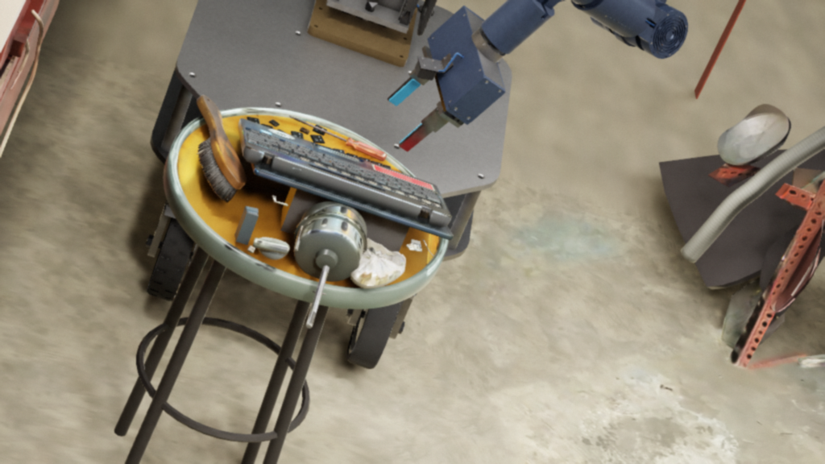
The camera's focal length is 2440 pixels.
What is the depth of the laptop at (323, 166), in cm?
325.7
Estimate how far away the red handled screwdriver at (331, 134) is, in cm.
348.6
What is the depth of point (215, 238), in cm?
316.0
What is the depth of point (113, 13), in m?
4.605
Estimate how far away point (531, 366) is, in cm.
416.8
